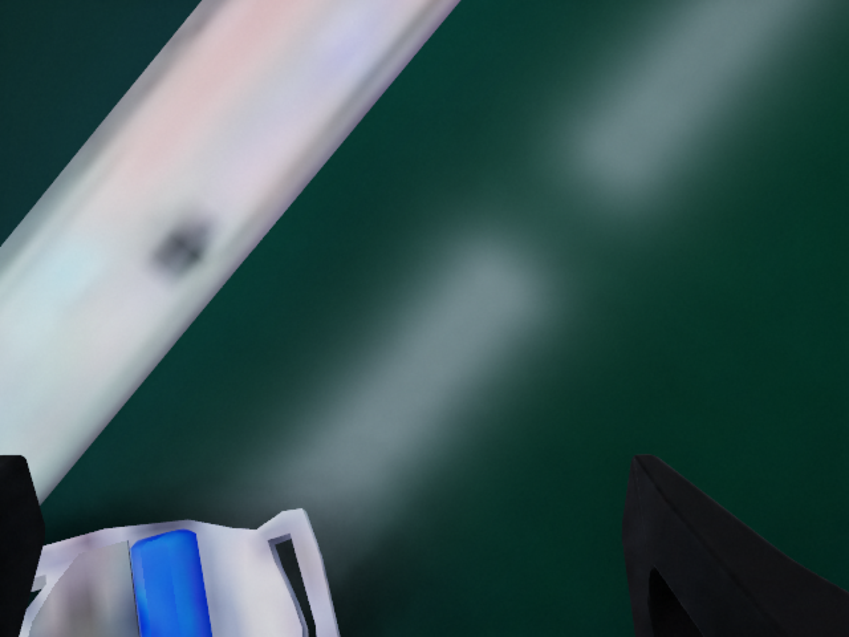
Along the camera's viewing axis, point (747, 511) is 19.8cm out.
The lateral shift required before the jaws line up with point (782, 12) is 8.6cm to the right.
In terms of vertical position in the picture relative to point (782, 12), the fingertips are further down.
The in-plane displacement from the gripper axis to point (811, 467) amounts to 9.4cm to the right and 4.5cm down.
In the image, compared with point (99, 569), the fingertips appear higher.
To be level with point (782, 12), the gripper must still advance 10.2cm.
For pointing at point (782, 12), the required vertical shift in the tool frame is up.
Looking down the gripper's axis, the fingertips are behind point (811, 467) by 5.9cm.
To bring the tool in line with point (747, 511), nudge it right.
